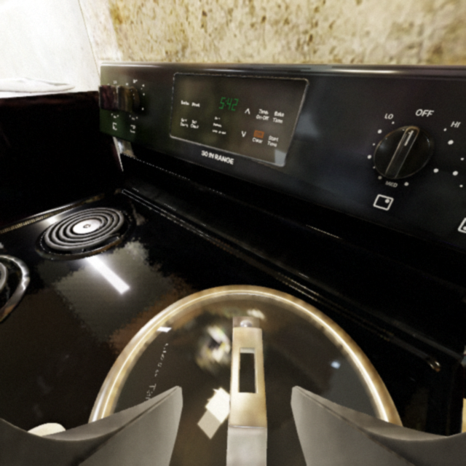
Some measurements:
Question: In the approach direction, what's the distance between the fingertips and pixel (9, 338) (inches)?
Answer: 6.5

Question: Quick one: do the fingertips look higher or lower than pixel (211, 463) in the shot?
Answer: higher

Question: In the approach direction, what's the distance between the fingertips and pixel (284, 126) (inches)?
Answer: 9.2

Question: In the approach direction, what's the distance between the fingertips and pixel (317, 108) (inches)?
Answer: 8.3

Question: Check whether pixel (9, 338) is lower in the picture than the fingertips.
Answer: no

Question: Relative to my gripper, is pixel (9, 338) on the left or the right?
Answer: left

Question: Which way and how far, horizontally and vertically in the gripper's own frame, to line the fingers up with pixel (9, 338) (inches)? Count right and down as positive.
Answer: (-11.5, 4.4)

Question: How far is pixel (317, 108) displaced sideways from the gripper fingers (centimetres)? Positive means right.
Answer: 9.3

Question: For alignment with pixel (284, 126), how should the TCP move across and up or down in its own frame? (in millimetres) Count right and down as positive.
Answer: (62, -147)

